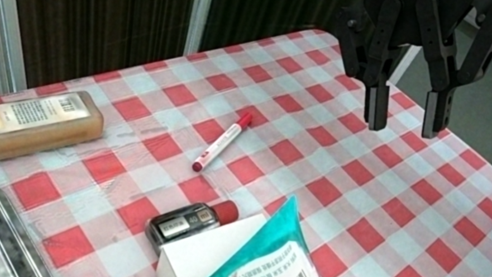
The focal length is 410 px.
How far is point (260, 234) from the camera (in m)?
0.374
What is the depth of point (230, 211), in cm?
47.3
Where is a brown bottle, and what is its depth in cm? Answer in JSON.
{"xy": [66, 112], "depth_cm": 48.5}
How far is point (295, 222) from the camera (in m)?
0.418
